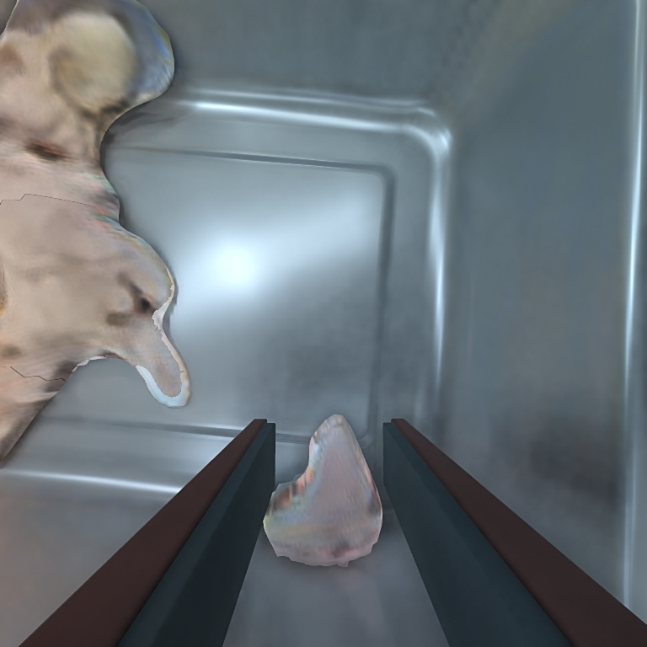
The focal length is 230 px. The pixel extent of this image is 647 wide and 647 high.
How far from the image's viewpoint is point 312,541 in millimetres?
72

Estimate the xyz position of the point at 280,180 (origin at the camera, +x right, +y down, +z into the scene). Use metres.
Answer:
(-0.017, -0.058, 0.094)

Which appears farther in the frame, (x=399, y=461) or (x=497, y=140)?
(x=497, y=140)

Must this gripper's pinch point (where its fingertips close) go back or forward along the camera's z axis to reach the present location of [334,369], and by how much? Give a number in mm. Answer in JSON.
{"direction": "forward", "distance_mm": 17}

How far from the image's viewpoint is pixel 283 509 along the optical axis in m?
0.076

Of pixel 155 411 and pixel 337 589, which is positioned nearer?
pixel 337 589

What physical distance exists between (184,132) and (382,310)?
111 mm

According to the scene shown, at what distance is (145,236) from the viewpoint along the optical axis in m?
0.093

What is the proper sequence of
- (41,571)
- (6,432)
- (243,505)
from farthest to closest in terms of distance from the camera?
1. (6,432)
2. (41,571)
3. (243,505)

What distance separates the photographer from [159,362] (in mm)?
89

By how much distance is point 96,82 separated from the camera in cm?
8.7

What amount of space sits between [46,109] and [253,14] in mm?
83

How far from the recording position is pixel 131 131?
9.7cm

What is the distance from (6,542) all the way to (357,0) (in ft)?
0.652

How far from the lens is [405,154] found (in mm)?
96

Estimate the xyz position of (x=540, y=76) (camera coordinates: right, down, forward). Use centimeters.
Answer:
(6.3, -7.2, 6.7)

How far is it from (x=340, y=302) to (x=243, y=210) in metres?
0.055

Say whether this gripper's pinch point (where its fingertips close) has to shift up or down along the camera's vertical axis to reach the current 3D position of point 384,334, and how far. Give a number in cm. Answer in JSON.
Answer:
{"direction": "up", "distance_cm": 3.7}

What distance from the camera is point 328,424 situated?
0.085m

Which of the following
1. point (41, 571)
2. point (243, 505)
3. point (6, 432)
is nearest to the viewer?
point (243, 505)

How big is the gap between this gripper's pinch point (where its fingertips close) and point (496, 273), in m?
0.078

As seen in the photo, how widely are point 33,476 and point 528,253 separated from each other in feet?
0.614

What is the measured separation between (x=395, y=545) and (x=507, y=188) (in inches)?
4.84

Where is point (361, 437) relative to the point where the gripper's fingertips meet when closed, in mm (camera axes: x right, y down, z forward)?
(13, 3, 16)

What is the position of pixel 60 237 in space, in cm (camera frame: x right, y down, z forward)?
(-8.8, -2.9, 7.8)

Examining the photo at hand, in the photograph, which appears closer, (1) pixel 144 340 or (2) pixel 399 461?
(2) pixel 399 461

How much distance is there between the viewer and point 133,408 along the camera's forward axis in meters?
0.089
